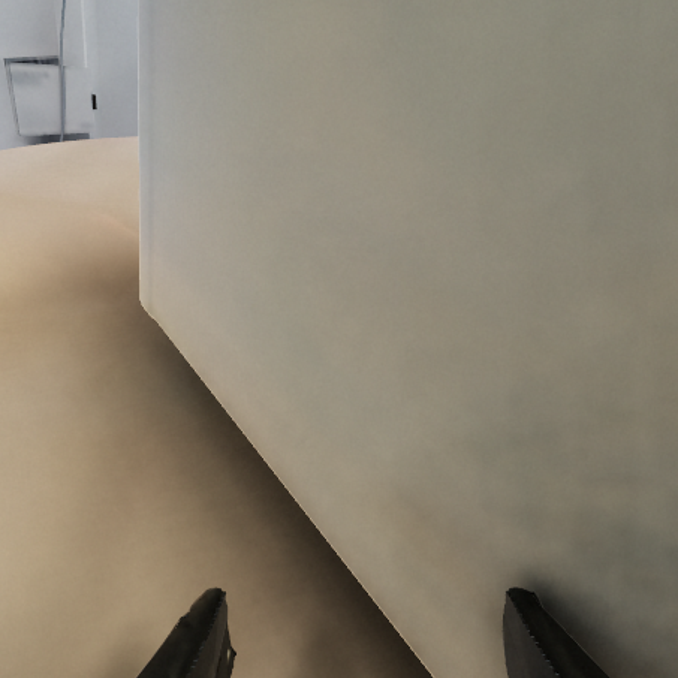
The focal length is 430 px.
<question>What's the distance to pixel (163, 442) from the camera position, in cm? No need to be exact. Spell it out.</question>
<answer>nineteen centimetres</answer>
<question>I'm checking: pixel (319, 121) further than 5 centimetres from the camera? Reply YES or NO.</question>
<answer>YES</answer>
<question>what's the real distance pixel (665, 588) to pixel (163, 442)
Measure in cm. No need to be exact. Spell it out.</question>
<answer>seventeen centimetres</answer>
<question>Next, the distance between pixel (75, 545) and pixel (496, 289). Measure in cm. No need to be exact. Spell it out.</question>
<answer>sixteen centimetres</answer>
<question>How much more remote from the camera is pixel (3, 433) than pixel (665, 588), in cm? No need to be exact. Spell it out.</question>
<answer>eleven centimetres</answer>
